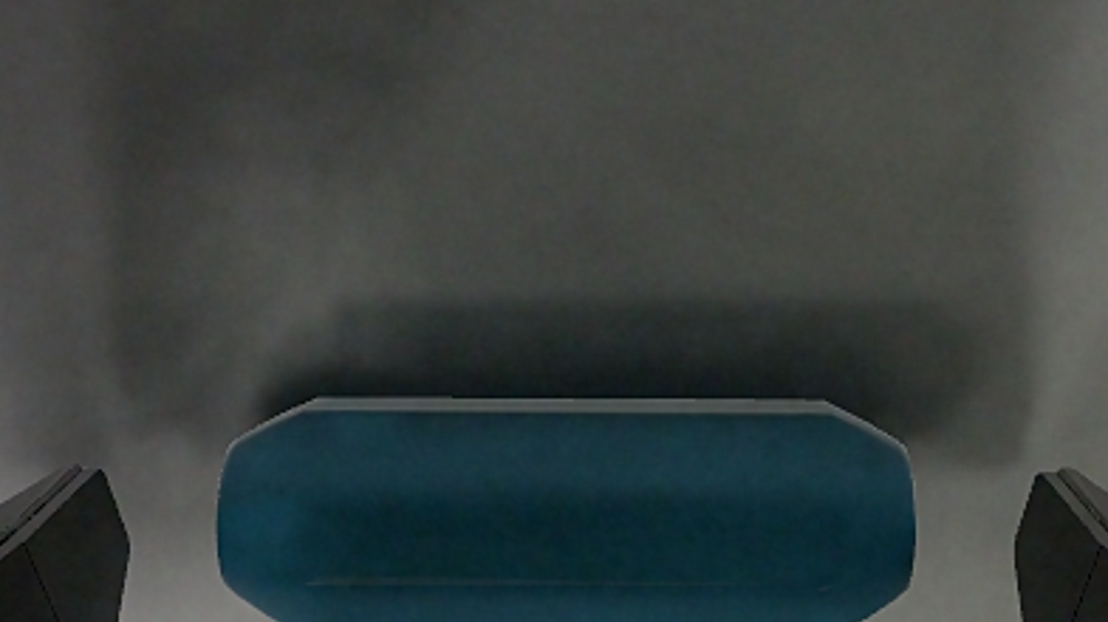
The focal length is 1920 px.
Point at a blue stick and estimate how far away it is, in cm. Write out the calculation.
Location: (699, 515)
Opposite edges: (218, 518), (915, 518)
Apparent size = 915 − 218 = 697 px
Real size ≈ 5.1 cm
Distance = focal length × real size / apparent size = 1920 × 5.1 / 697 = 14.0 cm
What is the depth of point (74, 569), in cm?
13.7
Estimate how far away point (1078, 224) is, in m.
0.14
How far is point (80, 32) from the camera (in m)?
0.12
